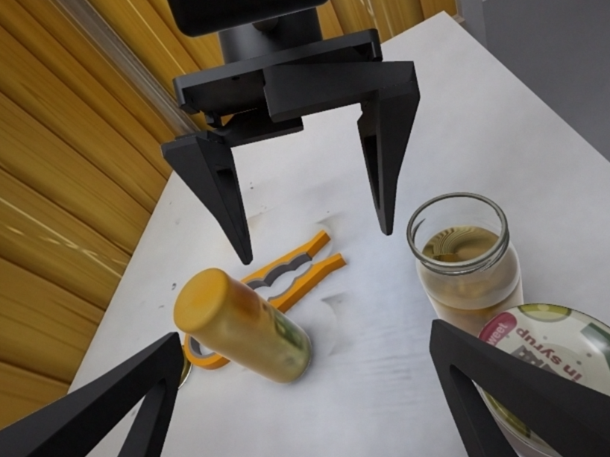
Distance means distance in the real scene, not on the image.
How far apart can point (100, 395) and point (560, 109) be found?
1.657 meters

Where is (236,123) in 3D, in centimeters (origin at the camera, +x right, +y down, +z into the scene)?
(-4.4, -6.8, 19.7)

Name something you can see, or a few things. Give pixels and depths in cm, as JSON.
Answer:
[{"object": "tall jar", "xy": [210, 294], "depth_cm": 23.2}]

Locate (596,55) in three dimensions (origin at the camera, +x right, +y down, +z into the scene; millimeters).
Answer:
(1228, -735, 1313)

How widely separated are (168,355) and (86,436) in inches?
1.45

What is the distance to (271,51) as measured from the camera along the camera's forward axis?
0.476 ft

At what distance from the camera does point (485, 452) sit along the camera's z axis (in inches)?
3.45

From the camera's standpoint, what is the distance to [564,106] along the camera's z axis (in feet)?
4.069

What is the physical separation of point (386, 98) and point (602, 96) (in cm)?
157.0

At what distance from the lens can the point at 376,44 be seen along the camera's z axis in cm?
14.1

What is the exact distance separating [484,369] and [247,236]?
142mm

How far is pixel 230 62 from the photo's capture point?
0.157m

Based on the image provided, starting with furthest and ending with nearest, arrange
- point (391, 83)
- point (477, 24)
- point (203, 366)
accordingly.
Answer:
1. point (477, 24)
2. point (203, 366)
3. point (391, 83)

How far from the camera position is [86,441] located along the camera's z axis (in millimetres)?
66

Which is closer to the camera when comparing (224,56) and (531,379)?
(531,379)

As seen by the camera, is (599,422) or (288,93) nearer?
(599,422)

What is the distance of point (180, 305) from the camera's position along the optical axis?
242 millimetres

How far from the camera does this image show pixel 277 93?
5.62 inches
